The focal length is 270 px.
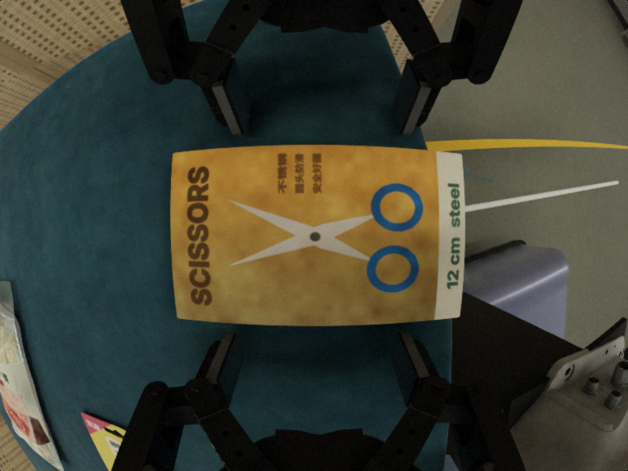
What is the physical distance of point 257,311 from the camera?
126 millimetres

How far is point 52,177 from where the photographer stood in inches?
5.61

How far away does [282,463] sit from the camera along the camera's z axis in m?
0.064

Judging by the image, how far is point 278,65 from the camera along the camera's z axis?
0.140m

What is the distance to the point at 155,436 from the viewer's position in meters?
0.067

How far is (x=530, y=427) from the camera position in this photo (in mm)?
132

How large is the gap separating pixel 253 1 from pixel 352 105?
92 mm

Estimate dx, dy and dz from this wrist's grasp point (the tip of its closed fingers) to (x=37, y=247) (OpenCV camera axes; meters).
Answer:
(-0.241, -0.049, 0.001)

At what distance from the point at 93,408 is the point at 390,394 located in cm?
25.8

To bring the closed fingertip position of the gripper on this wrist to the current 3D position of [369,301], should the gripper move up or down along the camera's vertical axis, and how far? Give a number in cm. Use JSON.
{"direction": "up", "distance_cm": 2.7}

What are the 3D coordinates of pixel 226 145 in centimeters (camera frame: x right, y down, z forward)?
(-4.9, -5.1, 14.2)

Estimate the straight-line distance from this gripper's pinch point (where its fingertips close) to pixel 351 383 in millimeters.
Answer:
39

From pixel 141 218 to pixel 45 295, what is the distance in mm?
140

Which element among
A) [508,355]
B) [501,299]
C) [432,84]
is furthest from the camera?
[501,299]

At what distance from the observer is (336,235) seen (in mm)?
125

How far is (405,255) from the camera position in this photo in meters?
0.125

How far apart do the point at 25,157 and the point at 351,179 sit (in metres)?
0.293

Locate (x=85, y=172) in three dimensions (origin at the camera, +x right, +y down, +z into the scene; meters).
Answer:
(-0.165, -0.046, 0.143)

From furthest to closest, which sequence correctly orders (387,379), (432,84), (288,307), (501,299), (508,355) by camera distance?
(501,299), (508,355), (387,379), (288,307), (432,84)

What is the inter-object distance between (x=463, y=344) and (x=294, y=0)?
35.6cm

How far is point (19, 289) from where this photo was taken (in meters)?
0.147

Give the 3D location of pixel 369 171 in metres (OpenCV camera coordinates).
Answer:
(0.026, -0.030, 0.123)

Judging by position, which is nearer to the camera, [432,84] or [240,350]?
[432,84]

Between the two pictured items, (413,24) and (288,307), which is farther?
(288,307)

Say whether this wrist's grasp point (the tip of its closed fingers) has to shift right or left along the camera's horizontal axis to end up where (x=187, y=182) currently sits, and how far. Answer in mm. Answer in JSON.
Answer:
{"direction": "left", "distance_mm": 65}

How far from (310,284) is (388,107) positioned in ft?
0.356

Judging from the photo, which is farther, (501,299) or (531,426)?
(501,299)
